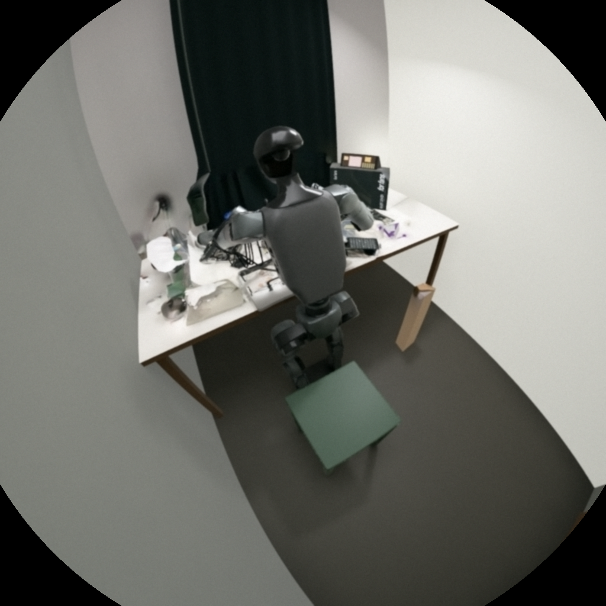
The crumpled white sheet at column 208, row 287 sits 32.8 inches from the camera.
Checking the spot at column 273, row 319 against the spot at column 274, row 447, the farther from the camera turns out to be the spot at column 273, row 319.
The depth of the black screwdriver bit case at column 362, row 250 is 37.6 inches.
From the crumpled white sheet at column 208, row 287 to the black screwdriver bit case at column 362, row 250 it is 24.3 inches.
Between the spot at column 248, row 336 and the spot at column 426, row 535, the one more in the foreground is the spot at column 426, row 535.
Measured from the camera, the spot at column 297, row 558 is 27.4 inches away.
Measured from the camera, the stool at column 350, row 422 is 30.8 inches away.
